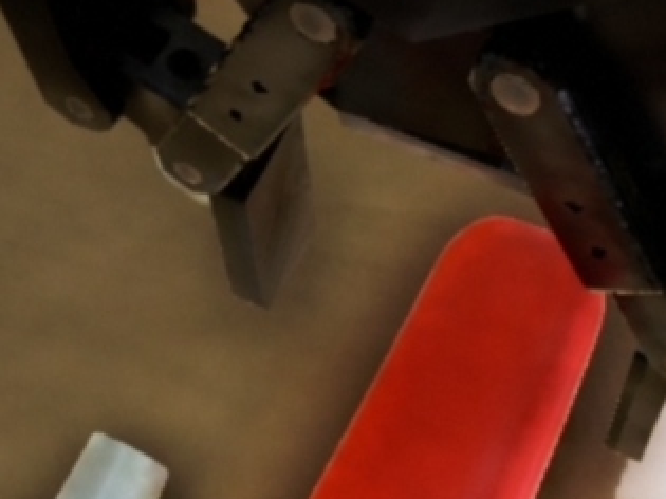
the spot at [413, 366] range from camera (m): 0.22
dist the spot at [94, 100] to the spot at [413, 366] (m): 0.08
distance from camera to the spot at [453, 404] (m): 0.21
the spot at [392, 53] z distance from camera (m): 0.15
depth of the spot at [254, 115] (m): 0.16
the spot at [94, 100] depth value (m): 0.19
